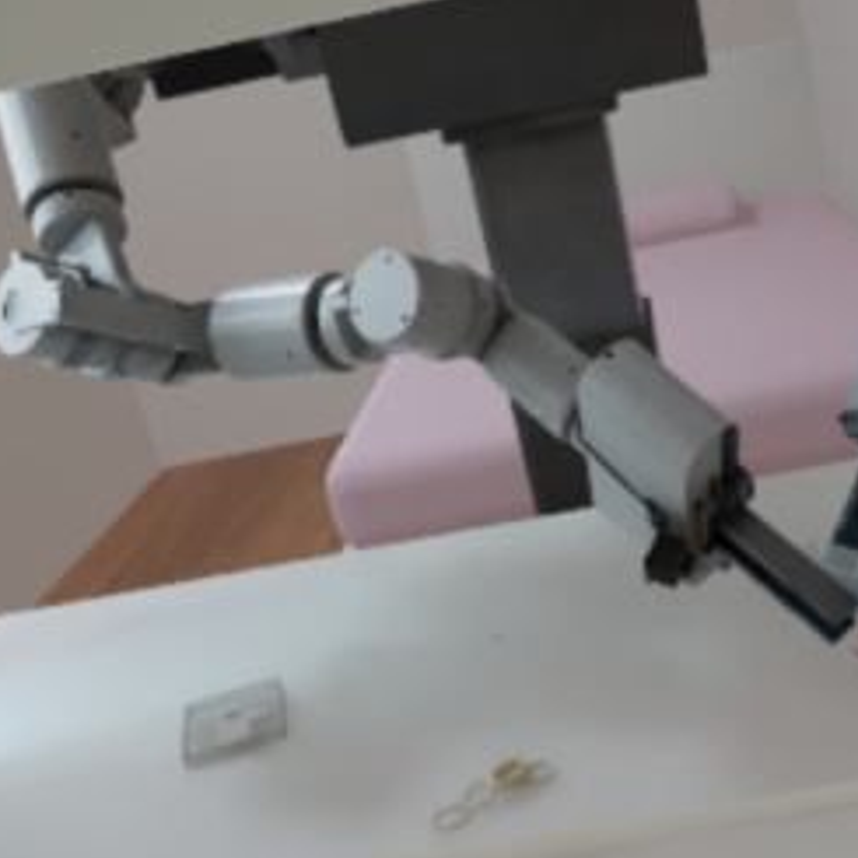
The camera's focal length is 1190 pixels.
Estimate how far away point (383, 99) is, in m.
0.96
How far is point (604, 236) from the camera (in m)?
1.03
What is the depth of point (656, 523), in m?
0.70
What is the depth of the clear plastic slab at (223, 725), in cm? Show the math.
True size ≈ 6.9 cm
Edge pixels: (182, 739), (286, 704)
Size in the image = sqrt((286 - 182)^2 + (739 - 704)^2) = 110 px
Distance = focal length * true size / size in the image = 1190 * 6.9 / 110 = 74.6 cm
